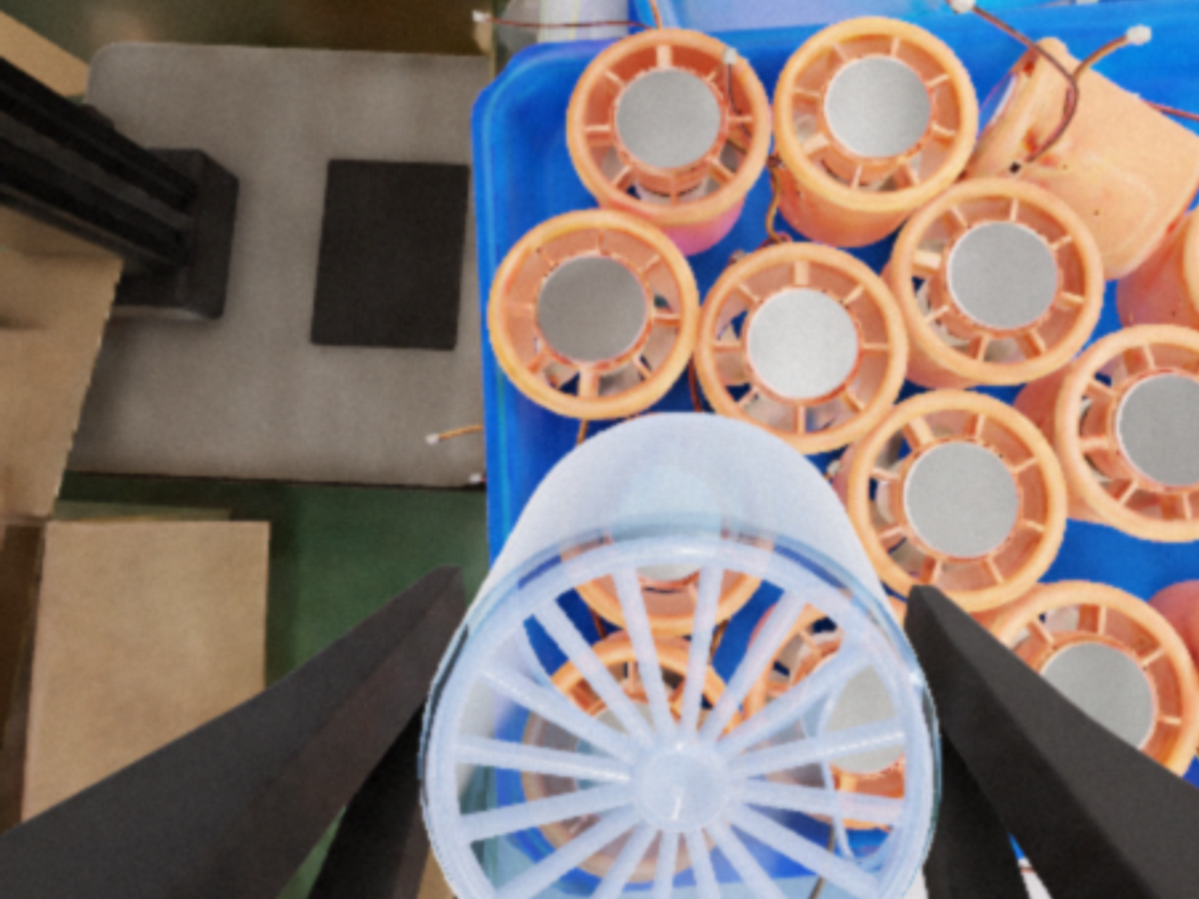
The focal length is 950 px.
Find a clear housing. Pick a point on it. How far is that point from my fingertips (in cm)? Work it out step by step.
Where the fingertips would meet: at (683, 615), depth ≈ 11.5 cm
Clear housing: at (519, 796), depth ≈ 12.2 cm
Ahead = object depth - fingertip depth = 12.2 - 11.5 = 0.7 cm
Right of the fingertips ≈ -2.1 cm
Down from the fingertips ≈ 2.5 cm
Total distance = √(ahead² + right² + down²) = √(0.7² + (-2.1)² + 2.5²) = 3.3 cm
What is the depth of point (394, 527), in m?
1.16
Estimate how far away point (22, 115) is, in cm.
69.4
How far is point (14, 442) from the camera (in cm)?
81.9
